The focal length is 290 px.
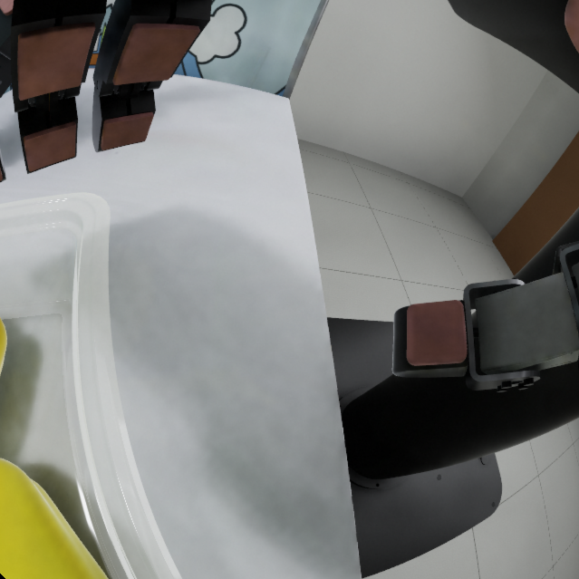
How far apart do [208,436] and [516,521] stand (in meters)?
1.550

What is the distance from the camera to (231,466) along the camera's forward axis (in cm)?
11.2

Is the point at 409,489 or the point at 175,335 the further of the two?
the point at 409,489

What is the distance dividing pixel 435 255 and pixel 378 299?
717mm

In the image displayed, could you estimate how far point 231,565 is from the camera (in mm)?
82

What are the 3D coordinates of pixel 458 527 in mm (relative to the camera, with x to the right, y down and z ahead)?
(334, 494, 387)

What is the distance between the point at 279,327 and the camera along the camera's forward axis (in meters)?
0.164

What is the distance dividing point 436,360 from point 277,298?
0.108 m

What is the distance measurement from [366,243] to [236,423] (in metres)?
1.507

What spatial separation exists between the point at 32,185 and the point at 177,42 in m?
0.195

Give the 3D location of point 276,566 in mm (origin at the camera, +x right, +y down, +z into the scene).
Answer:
(-7, 119, 86)

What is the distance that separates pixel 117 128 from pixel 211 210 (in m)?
0.109

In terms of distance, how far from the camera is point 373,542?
13.97 inches

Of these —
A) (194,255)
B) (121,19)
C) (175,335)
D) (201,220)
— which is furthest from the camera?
(201,220)

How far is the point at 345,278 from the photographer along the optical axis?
1311 mm

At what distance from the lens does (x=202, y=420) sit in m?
0.120

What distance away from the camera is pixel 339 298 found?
48.19 inches

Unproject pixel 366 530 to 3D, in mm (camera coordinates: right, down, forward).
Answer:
(123, 411, 368)

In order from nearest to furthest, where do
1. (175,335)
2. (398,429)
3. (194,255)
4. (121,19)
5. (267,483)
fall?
(121,19), (267,483), (175,335), (194,255), (398,429)

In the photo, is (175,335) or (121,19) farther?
(175,335)

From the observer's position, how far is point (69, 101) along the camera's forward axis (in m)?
0.077

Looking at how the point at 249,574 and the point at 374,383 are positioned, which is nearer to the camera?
the point at 249,574

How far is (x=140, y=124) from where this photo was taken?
105 millimetres
